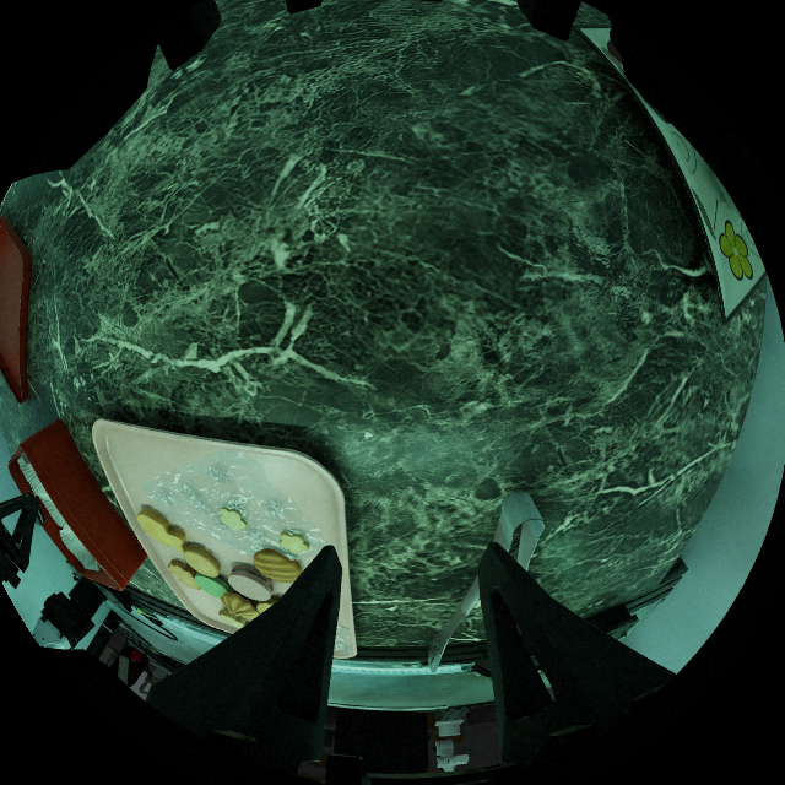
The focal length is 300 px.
Question: The point at <443, 291>: left or right of the hand? Reply in plain English.
Answer: In the photo, the point at <443, 291> is found to the right of the gripper.

Question: The clear wrapper at <210, 477>: left or right of the hand? Reply in plain English.
Answer: In the photo, the clear wrapper at <210, 477> is found to the left of the gripper.

Question: The pink round cookie at <253, 586>: left or right of the hand? Reply in plain English.
Answer: In the photo, the pink round cookie at <253, 586> is found to the left of the gripper.

Question: The striped oval cookie at <287, 574>: left or right of the hand? Reply in plain English.
Answer: In the photo, the striped oval cookie at <287, 574> is found to the left of the gripper.

Question: The red box at <86, 523>: left or right of the hand? Reply in plain English.
Answer: In the photo, the red box at <86, 523> is found to the left of the gripper.

Question: The gripper should point straight at the point at <422, 92>. How far must it move in each in-plane direction (inches)? Reply in plain English.
Answer: You point straight at the point at <422, 92> after moving 0.3 inches to the right and 7.3 inches up.

Question: camera to the striped oval cookie at <287, 574> distance pls
(in inches) Reply in plain English.
Answer: The striped oval cookie at <287, 574> sits 7.3 inches from the camera.

Question: What is the projected distance from the fingertips to the clear wrapper at <210, 477> along the approach direction (inches)? Reply in plain English.
Answer: The forward distance from the fingertips along the gripper's pointing direction to the clear wrapper at <210, 477> is 2.7 inches.

